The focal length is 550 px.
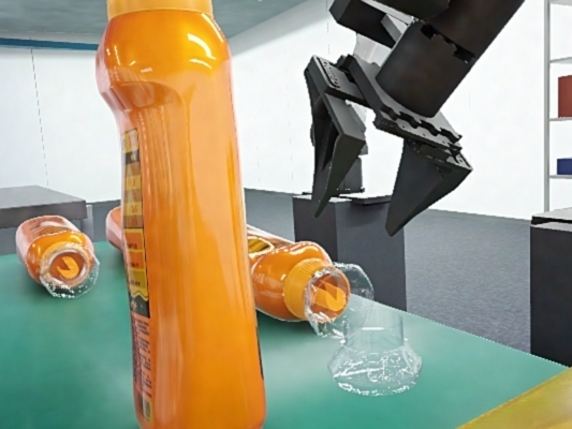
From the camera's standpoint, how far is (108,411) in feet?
1.190

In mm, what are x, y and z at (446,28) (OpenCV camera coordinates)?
(109, -126, 369)

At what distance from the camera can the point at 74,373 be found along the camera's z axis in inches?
16.85

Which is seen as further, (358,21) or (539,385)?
(358,21)

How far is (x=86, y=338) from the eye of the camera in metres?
0.508

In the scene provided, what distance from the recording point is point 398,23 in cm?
45.2

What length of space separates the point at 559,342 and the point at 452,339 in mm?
172

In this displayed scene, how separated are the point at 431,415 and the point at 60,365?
0.970 feet

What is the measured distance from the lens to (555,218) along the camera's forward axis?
572 mm

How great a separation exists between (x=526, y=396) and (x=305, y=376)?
14.7 cm

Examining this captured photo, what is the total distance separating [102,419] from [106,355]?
116 mm

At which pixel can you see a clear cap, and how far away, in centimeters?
[326, 307], 44.2 centimeters

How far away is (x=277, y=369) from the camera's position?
1.348 ft

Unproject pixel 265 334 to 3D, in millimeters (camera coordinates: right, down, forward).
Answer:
(-18, 107, 488)

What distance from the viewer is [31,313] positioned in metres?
0.598

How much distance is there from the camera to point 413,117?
15.60 inches

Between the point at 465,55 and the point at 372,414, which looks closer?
the point at 372,414

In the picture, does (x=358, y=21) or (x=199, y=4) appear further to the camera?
(x=358, y=21)
